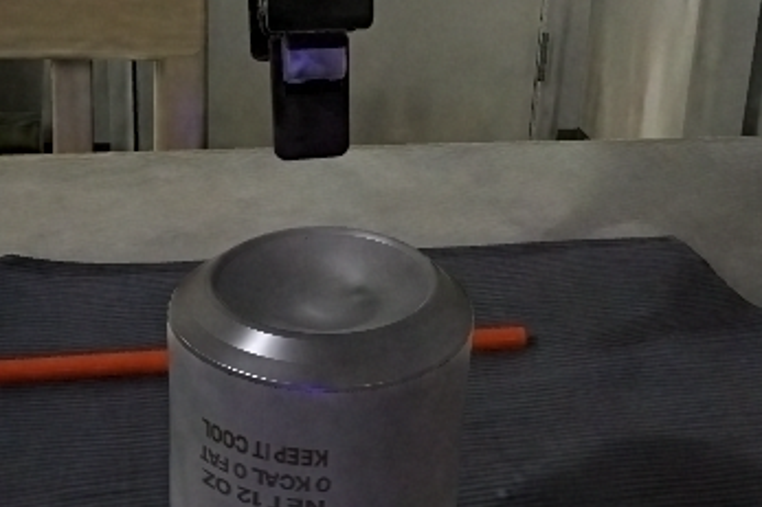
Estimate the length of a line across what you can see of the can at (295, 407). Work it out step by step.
Physical size ≈ 6.3 cm
Opposite edges: (169, 407), (465, 407)
Size in pixels = 465 - 169 = 296 px
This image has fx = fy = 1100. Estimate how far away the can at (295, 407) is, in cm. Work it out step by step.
Distance = focal length * physical size / size in pixels = 1100 * 6.3 / 296 = 23.4 cm
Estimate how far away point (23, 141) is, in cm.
219.4
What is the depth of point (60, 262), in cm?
48.9
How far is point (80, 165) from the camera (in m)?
0.604
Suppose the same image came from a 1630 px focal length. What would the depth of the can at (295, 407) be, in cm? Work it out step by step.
Distance = focal length * physical size / size in pixels = 1630 * 6.3 / 296 = 34.7 cm
